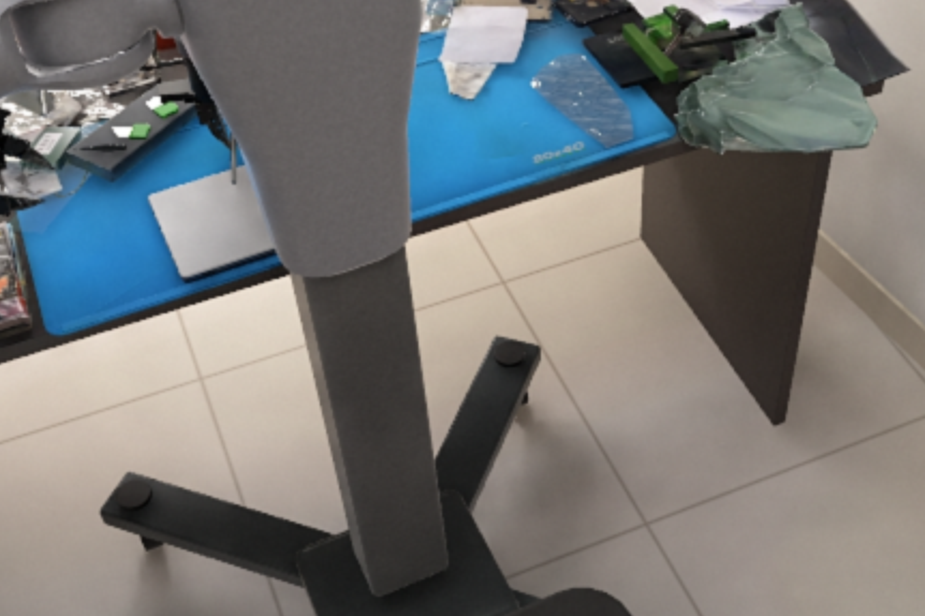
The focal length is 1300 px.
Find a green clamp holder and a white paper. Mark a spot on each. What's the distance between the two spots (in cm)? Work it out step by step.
Green clamp holder: at (670, 31), depth ≈ 185.5 cm
White paper: at (507, 33), depth ≈ 188.3 cm
Difference across the image ≈ 23.3 cm
Depth difference = 188.3 - 185.5 = 2.8 cm
Straight-line distance = √(difference across the image² + depth difference²) = √(23.3² + 2.8²) = 23.5 cm
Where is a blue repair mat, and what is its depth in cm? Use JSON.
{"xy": [453, 149], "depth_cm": 172.0}
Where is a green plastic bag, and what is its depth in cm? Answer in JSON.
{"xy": [771, 80], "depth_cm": 175.8}
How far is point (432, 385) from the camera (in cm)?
245.4
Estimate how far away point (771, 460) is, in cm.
232.4
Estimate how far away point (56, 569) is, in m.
2.185
